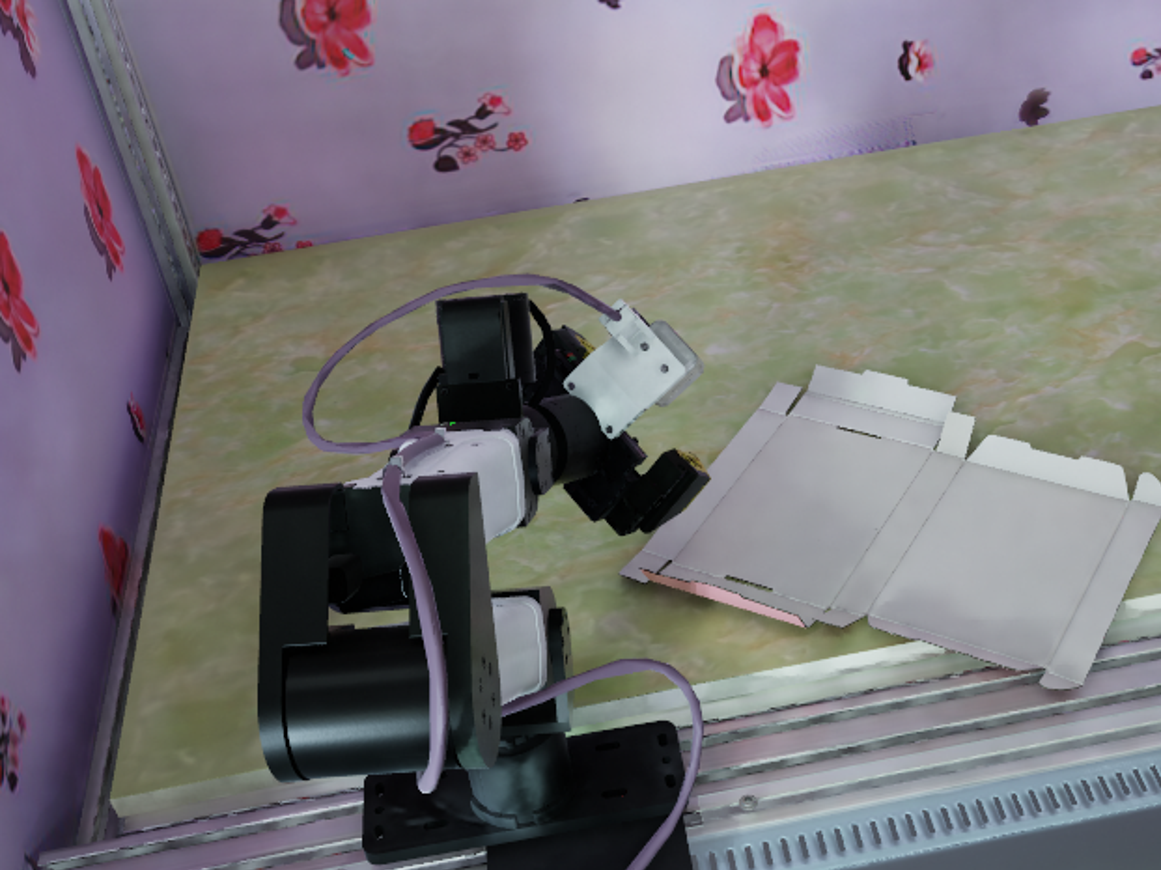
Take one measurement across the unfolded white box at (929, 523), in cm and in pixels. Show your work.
Actual size ≈ 33.8 cm
Endpoints: (711, 464), (1132, 578)
Apparent size = sqrt((1132 - 711)^2 + (578 - 464)^2) = 436 px
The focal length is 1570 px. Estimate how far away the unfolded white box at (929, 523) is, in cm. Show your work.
Distance from the camera = focal length * actual size / apparent size = 1570 * 33.8 / 436 = 121.7 cm
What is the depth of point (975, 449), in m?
1.241
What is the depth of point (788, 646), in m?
1.088
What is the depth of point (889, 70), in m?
1.599
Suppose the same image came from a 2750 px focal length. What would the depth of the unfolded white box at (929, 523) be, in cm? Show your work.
Distance from the camera = focal length * actual size / apparent size = 2750 * 33.8 / 436 = 213.2 cm
